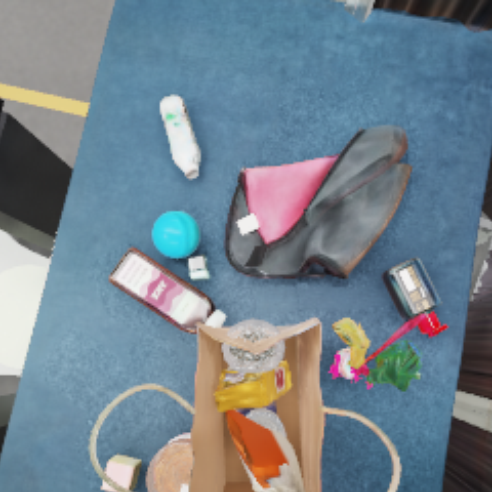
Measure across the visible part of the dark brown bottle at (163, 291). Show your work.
Actual span ~ 5.4 cm
Edge pixels: (151, 309), (175, 275)
Span in pixels = sqrt((175 - 151)**2 + (309 - 275)**2) = 42 px
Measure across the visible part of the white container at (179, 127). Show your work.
Actual span ~ 12.0 cm
Edge pixels: (172, 96), (192, 178)
Span in pixels = sqrt((192 - 172)**2 + (178 - 96)**2) = 84 px
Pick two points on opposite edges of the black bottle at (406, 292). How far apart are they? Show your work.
Actual span ~ 5.6 cm
Edge pixels: (391, 300), (431, 281)
Span in pixels = sqrt((431 - 391)**2 + (300 - 281)**2) = 44 px
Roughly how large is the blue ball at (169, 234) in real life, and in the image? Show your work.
Actual span ~ 6.2 cm
Edge pixels: (151, 234), (200, 234)
Span in pixels = 200 - 151 = 49 px
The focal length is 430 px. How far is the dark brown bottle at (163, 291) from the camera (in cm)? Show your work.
Depth = focal length * actual span / span in pixels = 430 * 5.4 / 42 = 55.3 cm
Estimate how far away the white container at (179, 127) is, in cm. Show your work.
Depth = focal length * actual span / span in pixels = 430 * 12.0 / 84 = 61.4 cm
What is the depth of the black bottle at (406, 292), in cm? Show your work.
Depth = focal length * actual span / span in pixels = 430 * 5.6 / 44 = 54.7 cm
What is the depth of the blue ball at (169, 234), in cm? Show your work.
Depth = focal length * actual span / span in pixels = 430 * 6.2 / 49 = 54.4 cm
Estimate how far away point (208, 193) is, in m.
0.62
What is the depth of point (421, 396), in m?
0.58
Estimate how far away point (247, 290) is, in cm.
60.1
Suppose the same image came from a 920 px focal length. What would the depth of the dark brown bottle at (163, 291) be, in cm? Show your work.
Depth = focal length * actual span / span in pixels = 920 * 5.4 / 42 = 118.3 cm
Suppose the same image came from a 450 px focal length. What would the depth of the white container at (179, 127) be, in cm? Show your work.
Depth = focal length * actual span / span in pixels = 450 * 12.0 / 84 = 64.3 cm
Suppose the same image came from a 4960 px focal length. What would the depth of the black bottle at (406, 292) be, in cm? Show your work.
Depth = focal length * actual span / span in pixels = 4960 * 5.6 / 44 = 631.3 cm
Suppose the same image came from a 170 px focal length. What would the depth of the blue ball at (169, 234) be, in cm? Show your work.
Depth = focal length * actual span / span in pixels = 170 * 6.2 / 49 = 21.5 cm
